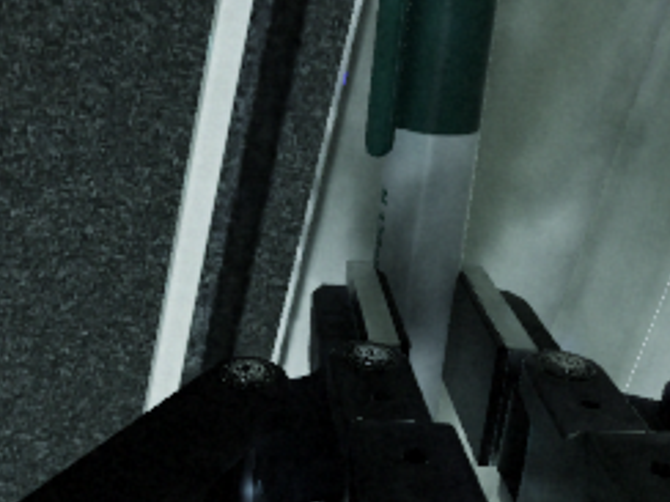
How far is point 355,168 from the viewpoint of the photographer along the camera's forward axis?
0.574 feet

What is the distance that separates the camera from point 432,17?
0.447ft

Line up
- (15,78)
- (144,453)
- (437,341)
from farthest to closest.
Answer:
(15,78) > (437,341) > (144,453)

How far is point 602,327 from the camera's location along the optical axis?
0.196 meters

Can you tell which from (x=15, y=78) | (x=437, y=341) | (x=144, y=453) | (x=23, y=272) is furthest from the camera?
(x=23, y=272)

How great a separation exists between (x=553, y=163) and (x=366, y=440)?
11.7 centimetres

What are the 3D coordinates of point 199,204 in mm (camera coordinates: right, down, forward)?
(-110, -38, 642)

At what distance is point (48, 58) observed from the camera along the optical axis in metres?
0.757

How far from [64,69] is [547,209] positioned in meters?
0.671

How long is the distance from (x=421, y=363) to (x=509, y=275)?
5.2cm

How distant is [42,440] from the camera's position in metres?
0.914

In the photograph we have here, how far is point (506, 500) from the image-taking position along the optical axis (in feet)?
0.423

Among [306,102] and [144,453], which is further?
[306,102]

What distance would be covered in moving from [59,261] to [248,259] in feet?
0.687

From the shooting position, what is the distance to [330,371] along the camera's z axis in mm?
117

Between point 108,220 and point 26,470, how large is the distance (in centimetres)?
32.7

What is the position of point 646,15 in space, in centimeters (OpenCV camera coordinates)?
(6.7, -5.1, 18.6)

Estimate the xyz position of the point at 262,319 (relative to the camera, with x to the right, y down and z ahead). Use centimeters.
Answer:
(-8.7, 8.0, 94.9)

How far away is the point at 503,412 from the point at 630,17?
0.099 metres

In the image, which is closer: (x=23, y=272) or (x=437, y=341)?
(x=437, y=341)

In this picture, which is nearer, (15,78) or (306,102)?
(15,78)

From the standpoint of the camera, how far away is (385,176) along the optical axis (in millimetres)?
151

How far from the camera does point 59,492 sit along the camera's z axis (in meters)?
0.087
